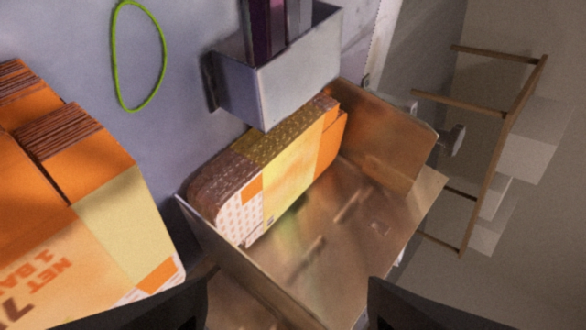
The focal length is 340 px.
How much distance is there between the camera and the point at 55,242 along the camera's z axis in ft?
0.462

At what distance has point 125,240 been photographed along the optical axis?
177 millimetres

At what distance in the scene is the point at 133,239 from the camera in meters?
0.181

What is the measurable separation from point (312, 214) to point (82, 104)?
0.913 ft

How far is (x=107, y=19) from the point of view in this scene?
0.518 ft

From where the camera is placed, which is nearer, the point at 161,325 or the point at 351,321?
the point at 161,325

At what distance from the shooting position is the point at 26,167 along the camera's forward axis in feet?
0.374

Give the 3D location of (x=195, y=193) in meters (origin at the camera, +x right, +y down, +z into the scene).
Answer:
(-0.081, 0.024, 0.278)

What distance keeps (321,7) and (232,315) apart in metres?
0.291

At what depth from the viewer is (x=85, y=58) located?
0.159 m

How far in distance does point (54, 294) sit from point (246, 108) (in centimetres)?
14.9

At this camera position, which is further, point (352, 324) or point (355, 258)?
point (355, 258)

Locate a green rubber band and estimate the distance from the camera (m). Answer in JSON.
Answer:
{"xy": [114, 53], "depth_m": 0.167}

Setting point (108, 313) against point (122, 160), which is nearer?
point (108, 313)

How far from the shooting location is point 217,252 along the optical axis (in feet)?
1.012

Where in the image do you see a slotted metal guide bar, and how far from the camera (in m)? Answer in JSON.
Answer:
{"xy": [288, 68], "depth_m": 0.225}

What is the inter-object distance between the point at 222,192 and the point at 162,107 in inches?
3.20

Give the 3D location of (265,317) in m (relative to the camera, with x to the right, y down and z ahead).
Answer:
(-0.028, 0.151, 0.332)

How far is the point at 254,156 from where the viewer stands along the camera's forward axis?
0.940 feet
